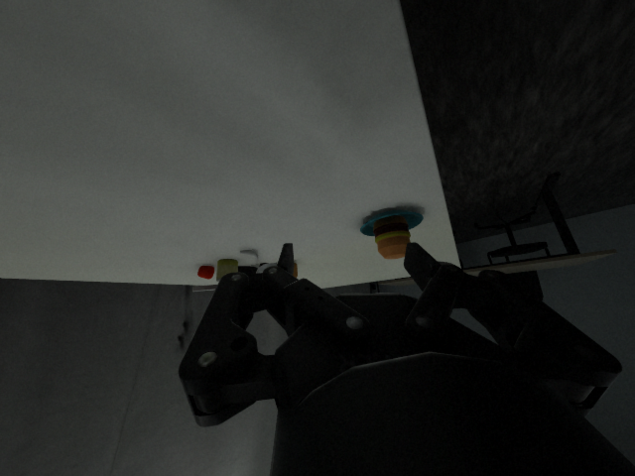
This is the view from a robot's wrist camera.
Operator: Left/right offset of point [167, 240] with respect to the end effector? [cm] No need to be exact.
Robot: 28 centimetres left to line up with point [167, 240].
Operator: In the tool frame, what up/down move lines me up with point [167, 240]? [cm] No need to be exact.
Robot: The TCP, moving up or down in the gripper's frame to center on point [167, 240], needs to go 7 centimetres down.
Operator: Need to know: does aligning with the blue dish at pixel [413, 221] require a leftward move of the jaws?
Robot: No
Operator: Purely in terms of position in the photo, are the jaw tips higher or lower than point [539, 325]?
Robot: In the photo, the jaw tips appear higher than point [539, 325].
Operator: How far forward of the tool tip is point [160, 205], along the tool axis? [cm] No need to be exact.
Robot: 9 centimetres or so.
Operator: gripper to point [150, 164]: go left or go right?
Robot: Left for point [150, 164].
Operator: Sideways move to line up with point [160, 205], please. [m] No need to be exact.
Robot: 0.21 metres left or so.
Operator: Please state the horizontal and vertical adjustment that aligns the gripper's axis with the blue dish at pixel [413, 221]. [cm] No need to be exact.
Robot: It's 13 centimetres right and 3 centimetres down in the gripper's frame.
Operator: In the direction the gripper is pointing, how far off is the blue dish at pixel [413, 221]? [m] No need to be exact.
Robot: Approximately 0.17 metres.
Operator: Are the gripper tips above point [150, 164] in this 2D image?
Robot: No.
